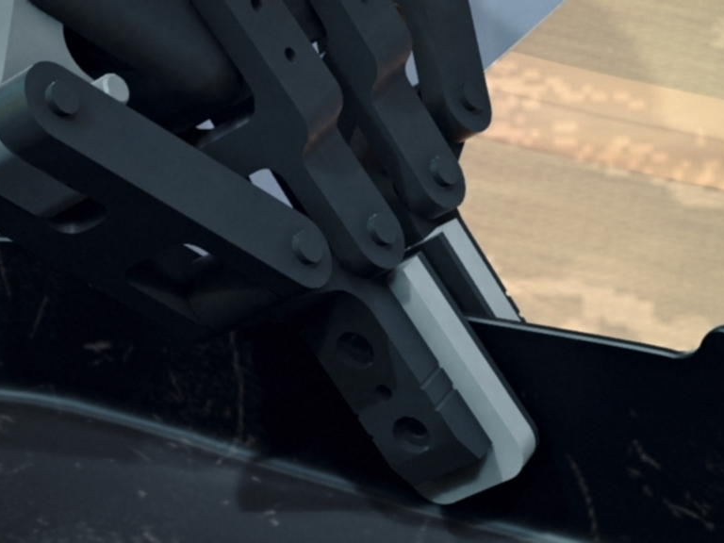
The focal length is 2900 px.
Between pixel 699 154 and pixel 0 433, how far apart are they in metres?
0.214

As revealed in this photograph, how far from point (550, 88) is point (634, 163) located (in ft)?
0.143

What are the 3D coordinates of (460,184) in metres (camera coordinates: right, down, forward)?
(0.016, -0.014, 0.460)

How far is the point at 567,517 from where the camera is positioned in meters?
0.463

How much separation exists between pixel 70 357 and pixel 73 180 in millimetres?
97

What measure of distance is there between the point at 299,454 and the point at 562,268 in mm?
136

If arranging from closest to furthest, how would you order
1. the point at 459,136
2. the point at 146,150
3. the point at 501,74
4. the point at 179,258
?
1. the point at 146,150
2. the point at 179,258
3. the point at 459,136
4. the point at 501,74

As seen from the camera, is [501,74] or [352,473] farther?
[501,74]

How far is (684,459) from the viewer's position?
1.467 ft

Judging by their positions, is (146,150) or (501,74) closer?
(146,150)

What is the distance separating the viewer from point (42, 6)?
412 mm

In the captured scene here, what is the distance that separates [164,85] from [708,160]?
24.5cm

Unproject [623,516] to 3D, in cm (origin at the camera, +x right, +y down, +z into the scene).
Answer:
(4.1, 3.9, 45.8)

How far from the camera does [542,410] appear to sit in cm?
45.5

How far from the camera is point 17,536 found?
478 mm

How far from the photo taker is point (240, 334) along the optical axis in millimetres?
477

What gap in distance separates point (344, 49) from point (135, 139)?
54mm

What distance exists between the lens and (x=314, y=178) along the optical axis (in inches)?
17.05

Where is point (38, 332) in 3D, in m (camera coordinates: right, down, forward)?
(-0.055, 0.010, 0.496)

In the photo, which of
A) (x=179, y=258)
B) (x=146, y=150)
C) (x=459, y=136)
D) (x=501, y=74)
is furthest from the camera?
(x=501, y=74)

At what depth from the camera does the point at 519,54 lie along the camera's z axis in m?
0.698

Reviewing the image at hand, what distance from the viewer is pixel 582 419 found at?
453 millimetres

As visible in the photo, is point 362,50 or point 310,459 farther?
point 310,459
